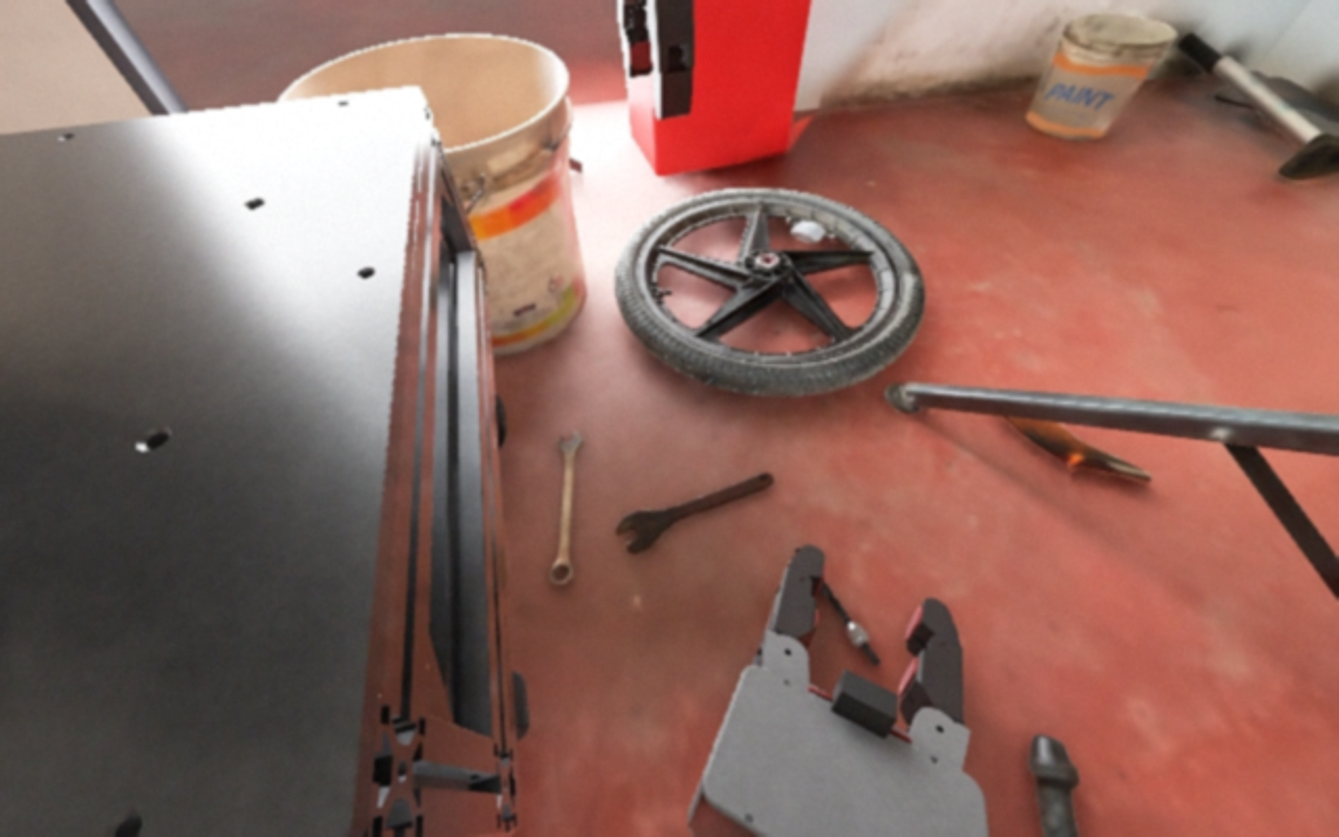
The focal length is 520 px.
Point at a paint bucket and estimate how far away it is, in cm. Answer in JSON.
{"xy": [1072, 82], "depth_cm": 111.8}
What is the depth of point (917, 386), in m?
0.70
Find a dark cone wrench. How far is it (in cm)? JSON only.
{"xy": [651, 524], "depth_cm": 61.9}
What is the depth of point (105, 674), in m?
0.16
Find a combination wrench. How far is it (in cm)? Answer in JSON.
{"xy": [568, 501], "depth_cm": 63.6}
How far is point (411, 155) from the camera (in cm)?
36.3
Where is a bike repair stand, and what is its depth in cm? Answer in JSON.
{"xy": [1204, 425], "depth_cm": 46.3}
